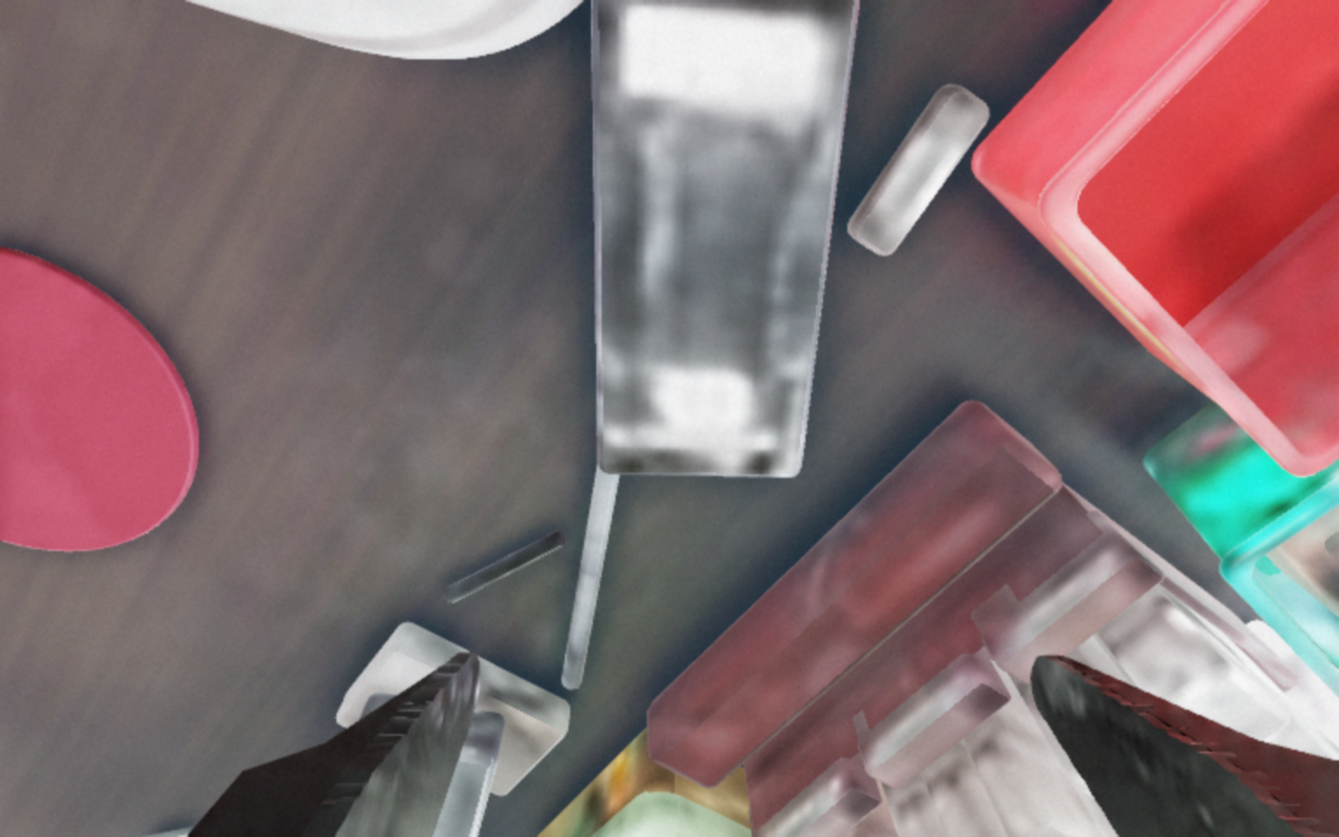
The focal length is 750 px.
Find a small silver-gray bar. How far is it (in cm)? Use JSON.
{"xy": [959, 128], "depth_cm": 16.9}
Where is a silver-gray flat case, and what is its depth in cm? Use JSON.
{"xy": [741, 161], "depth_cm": 16.0}
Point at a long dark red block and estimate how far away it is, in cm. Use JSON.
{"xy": [863, 553], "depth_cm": 20.4}
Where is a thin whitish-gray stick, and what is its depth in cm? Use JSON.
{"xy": [598, 541], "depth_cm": 21.8}
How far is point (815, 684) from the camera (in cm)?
22.2
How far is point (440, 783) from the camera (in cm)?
8.5
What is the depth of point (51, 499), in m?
0.207
